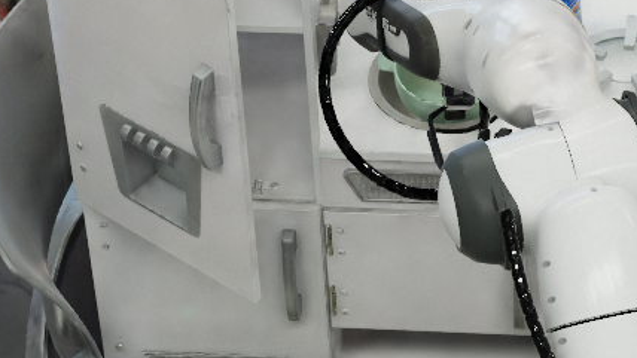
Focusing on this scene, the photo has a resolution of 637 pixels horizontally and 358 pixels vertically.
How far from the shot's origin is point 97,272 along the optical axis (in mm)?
3468

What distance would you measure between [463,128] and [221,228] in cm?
26.8

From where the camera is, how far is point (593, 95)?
8.905 feet

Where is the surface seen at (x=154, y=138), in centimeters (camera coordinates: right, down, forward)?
(-16.4, -4.0, 321.5)

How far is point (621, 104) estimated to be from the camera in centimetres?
270.6

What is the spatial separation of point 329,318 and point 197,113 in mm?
485

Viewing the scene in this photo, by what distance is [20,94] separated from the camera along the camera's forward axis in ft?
11.81

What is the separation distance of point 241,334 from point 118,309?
0.451 ft

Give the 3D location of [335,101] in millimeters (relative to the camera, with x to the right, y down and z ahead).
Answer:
(18, -81, 3352)

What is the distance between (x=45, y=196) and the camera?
142.91 inches

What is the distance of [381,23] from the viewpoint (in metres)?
2.93

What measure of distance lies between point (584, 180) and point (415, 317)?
0.84 metres

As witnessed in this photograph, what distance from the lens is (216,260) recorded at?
3.27 meters

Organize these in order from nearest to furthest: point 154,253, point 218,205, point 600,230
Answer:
point 600,230, point 218,205, point 154,253

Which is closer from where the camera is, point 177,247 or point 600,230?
point 600,230

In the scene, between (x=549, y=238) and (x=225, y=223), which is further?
(x=225, y=223)

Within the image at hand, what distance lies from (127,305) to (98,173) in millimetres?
223

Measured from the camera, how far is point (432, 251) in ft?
11.13

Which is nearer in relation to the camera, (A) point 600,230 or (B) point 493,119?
(A) point 600,230

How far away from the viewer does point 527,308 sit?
258.2 cm

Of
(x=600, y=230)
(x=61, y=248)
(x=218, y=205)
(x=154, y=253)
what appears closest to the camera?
(x=600, y=230)

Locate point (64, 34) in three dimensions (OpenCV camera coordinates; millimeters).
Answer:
(-253, -144, 3215)

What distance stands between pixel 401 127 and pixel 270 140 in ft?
0.60
